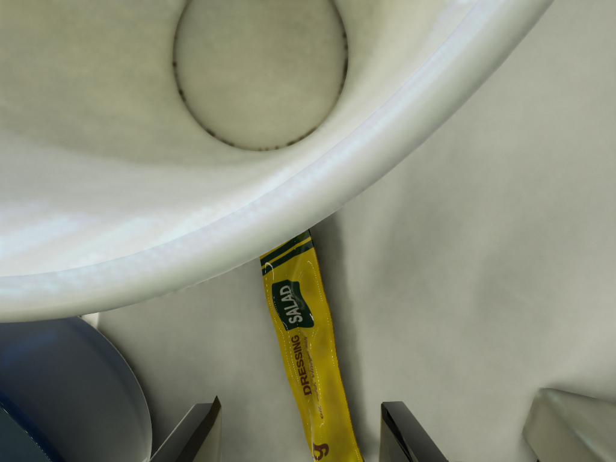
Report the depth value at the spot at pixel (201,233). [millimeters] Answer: 22
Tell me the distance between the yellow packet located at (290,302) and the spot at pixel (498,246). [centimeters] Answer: 8.4
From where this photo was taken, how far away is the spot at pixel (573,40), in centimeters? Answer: 11.9
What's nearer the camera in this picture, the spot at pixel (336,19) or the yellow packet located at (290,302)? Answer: spot at pixel (336,19)
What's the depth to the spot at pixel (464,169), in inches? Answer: 5.1
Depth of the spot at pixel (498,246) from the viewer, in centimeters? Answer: 13.5
